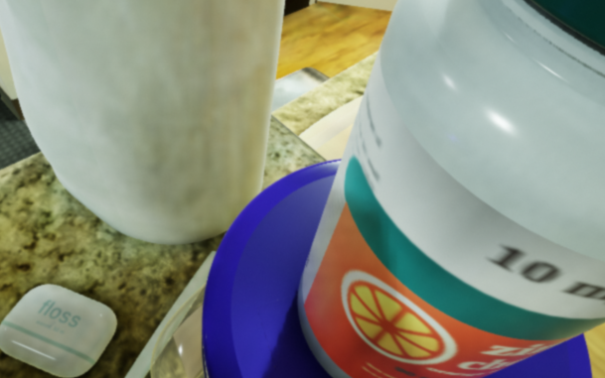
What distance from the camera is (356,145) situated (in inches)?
2.32

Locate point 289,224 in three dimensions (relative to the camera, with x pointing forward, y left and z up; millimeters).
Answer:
(124, 4, -11)

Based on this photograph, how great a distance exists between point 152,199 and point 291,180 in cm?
14.8

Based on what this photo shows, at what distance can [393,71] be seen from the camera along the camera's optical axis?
0.150 feet

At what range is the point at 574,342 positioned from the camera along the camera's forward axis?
114 mm

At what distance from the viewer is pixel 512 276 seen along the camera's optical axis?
0.142 ft

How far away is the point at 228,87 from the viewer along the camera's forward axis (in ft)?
0.668

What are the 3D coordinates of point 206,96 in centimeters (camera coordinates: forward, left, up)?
(19.9, 4.7, 4.5)

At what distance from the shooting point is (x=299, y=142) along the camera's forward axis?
387mm

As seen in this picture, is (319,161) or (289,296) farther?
(319,161)

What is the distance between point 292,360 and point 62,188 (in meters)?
0.289

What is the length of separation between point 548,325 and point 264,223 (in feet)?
0.280

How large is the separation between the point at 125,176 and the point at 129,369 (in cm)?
12.0

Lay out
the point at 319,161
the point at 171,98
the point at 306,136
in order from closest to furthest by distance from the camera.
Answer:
1. the point at 171,98
2. the point at 319,161
3. the point at 306,136

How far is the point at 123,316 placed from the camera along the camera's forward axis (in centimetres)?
26.8

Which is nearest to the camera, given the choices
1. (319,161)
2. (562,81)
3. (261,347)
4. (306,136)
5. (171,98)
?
(562,81)

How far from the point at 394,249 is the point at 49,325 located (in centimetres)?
25.5

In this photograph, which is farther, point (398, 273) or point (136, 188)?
point (136, 188)

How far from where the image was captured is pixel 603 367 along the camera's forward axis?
38.8cm

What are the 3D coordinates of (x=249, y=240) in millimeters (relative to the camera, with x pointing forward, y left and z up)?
(119, 15, -15)

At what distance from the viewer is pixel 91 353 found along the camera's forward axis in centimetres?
23.7

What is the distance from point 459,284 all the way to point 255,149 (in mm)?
228

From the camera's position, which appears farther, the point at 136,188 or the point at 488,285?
the point at 136,188
